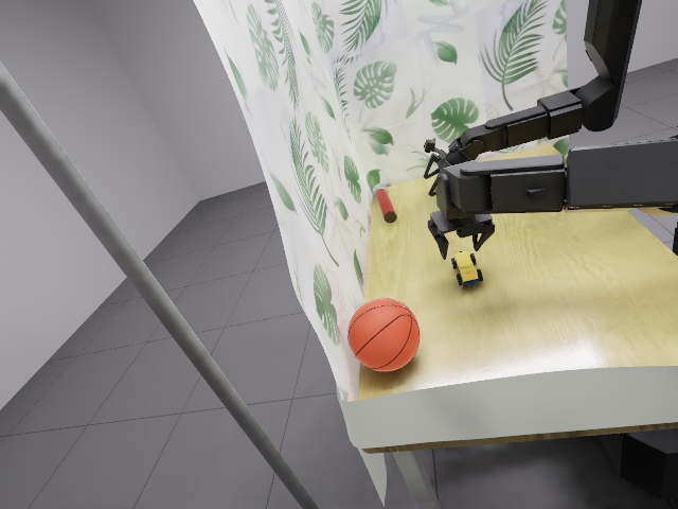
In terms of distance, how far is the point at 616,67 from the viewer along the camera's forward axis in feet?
3.00

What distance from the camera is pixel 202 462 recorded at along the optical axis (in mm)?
1604

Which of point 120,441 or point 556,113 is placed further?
point 120,441

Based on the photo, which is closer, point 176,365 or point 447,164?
point 447,164

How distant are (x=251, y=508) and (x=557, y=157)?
146.5 centimetres

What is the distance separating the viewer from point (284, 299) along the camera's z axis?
2.42 meters

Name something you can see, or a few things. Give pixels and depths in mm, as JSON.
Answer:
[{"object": "orange basketball", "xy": [384, 348], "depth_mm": 640}, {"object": "red cylinder", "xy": [386, 205], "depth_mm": 1206}]

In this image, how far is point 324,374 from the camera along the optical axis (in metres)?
1.79

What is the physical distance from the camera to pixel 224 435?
5.537 feet

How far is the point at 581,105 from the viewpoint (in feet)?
3.22

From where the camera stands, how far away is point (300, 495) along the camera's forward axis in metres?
0.56

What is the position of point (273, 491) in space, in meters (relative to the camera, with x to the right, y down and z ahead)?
(-0.237, 0.860, 1.398)

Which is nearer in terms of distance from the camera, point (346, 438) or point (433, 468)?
point (433, 468)

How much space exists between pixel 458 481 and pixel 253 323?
144.2 cm

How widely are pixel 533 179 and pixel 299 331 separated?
170.5 cm

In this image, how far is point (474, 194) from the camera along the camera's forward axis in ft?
2.05

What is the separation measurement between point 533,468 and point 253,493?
0.97 metres

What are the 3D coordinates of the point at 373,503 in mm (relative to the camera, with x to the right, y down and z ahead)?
(112, 808, 1253)
